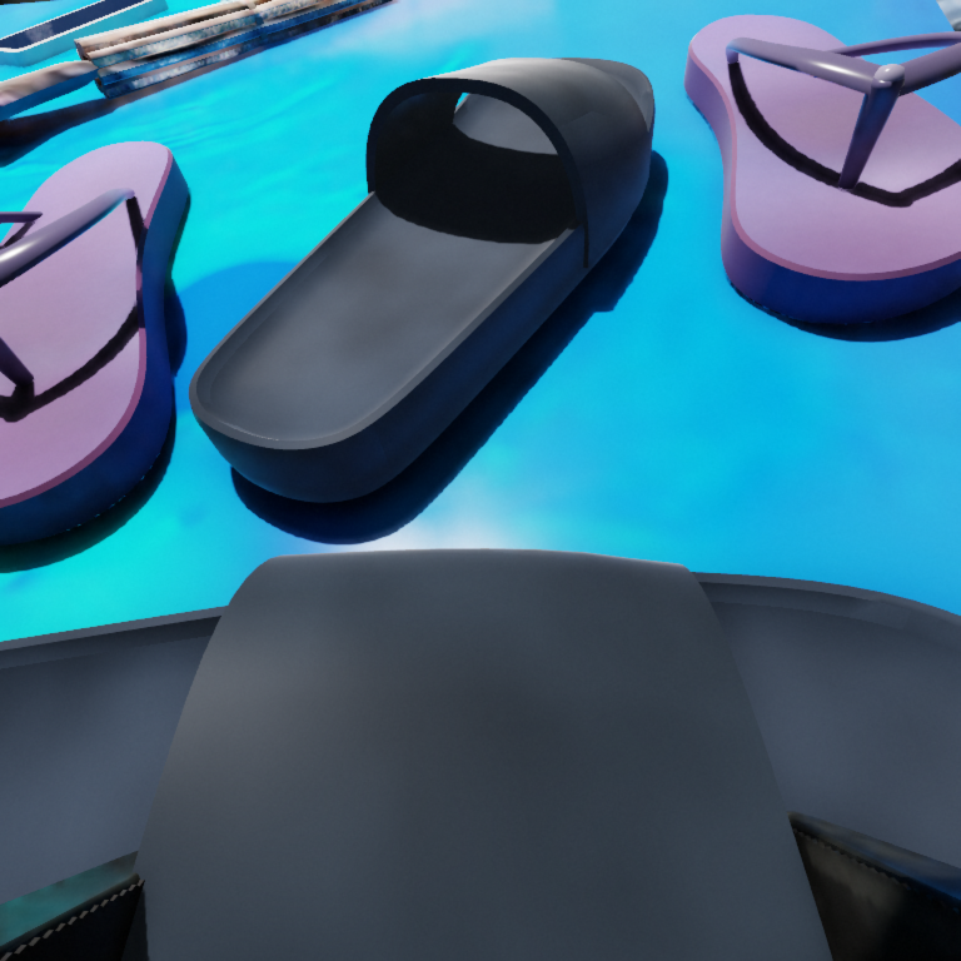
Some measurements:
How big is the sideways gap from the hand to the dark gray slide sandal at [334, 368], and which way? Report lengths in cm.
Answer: 4.6 cm left or so.
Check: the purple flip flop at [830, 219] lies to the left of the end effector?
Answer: no
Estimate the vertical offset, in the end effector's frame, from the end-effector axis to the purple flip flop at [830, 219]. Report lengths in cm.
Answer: The gripper should go 13.1 cm up.
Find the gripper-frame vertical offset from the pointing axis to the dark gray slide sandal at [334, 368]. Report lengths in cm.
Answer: Move the gripper 7.8 cm up.
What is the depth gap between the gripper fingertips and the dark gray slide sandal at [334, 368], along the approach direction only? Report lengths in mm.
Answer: Approx. 104 mm.
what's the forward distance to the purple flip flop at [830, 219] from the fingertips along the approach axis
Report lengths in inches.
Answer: Roughly 4.8 in.
